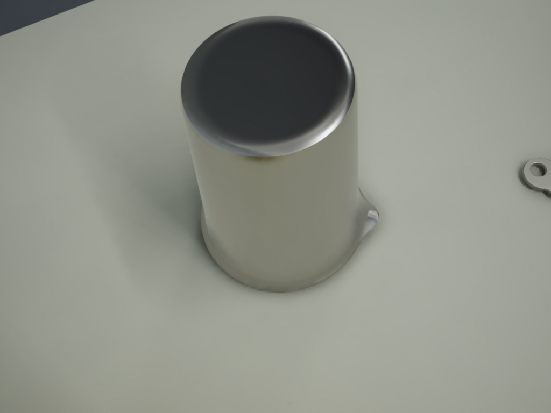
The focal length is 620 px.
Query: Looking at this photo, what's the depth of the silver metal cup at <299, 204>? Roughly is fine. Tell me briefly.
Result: 0.17 m, roughly.
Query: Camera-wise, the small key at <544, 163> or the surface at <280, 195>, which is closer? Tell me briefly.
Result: That's the surface at <280, 195>.
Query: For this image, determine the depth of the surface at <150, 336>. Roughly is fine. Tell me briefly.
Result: 0.21 m, roughly.
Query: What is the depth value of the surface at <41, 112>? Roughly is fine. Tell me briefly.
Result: 0.26 m, roughly.
